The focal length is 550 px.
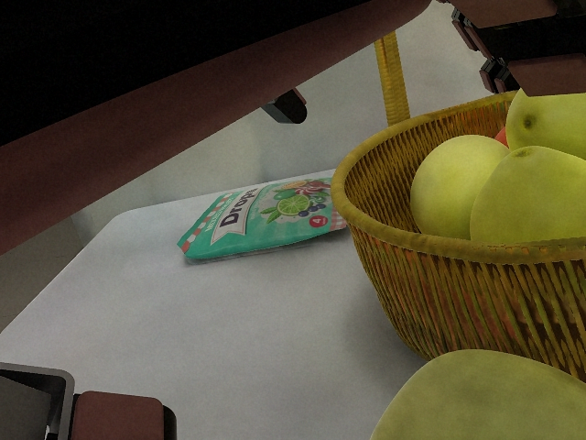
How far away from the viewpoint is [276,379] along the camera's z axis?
29.8 cm

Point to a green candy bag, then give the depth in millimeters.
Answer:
[265, 209], 482 millimeters

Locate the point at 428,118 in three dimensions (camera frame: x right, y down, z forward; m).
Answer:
(0.097, -0.072, 0.393)

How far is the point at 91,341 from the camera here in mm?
387

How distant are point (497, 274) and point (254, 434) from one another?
5.37 inches

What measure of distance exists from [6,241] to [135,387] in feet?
1.083

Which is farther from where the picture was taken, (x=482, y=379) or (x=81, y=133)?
(x=482, y=379)

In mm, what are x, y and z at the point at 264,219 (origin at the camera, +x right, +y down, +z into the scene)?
(-24, 0, 468)

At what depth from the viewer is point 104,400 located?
13.0cm

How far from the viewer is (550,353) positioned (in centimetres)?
22.3

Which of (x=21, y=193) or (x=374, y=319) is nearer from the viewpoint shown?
(x=21, y=193)

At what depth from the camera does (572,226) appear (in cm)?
25.0

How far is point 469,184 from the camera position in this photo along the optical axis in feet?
1.046

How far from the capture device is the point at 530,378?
14.7 cm

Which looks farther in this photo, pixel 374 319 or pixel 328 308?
pixel 328 308

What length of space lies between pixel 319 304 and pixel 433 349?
0.109 metres

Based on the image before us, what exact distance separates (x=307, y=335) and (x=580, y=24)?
223mm

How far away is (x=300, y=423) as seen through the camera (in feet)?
0.861
